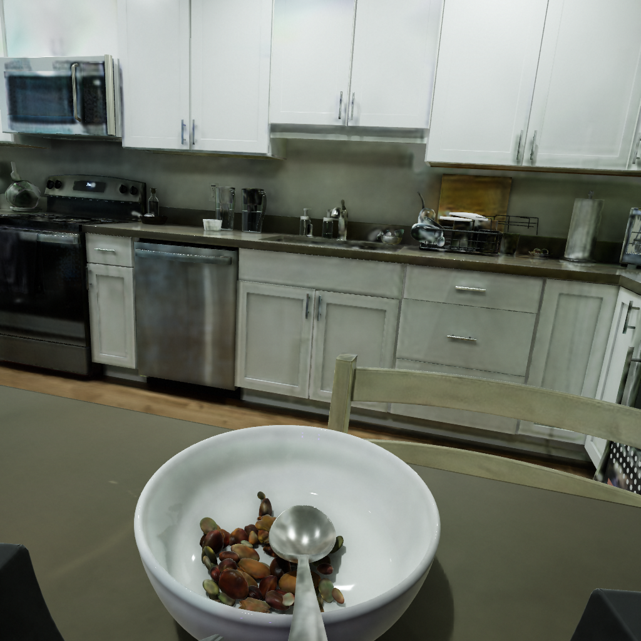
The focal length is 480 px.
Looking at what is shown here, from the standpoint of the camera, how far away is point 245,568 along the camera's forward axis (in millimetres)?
271

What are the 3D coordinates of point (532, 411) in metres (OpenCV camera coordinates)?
(0.273, 0.117, 0.618)

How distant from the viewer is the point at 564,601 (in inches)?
11.65

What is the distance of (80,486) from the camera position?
0.378 metres

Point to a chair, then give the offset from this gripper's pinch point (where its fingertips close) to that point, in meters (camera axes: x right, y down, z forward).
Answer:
(542, 400), offset (0.288, 0.006, 0.475)

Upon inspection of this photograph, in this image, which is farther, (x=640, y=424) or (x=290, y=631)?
(x=640, y=424)

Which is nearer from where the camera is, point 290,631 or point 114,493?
point 290,631

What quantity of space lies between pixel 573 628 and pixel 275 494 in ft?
0.638

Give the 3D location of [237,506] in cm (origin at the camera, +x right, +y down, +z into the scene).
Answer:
(-5.5, 12.4, 31.8)

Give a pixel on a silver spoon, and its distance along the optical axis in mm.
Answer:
(297, 536), 294 mm

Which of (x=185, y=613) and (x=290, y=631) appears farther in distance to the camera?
(x=185, y=613)

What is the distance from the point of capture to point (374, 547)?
292 millimetres

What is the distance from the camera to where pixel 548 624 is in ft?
0.914

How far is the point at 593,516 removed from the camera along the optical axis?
1.250ft

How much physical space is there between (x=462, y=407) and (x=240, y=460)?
0.394 m

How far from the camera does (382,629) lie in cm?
21.1

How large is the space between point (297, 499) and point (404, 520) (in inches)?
3.08

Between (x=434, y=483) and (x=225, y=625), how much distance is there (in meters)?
0.260

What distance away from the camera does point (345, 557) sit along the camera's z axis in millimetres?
289
